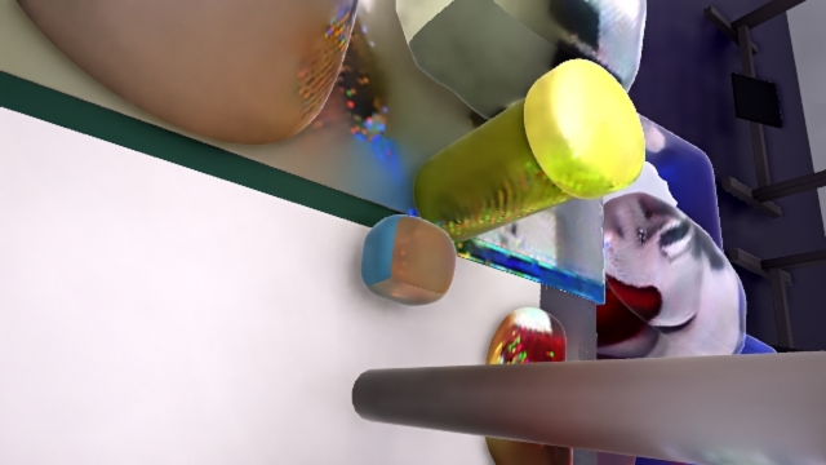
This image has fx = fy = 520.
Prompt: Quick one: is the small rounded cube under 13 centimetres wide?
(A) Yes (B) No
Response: (A) Yes

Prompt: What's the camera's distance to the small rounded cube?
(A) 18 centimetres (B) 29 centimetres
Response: (B) 29 centimetres

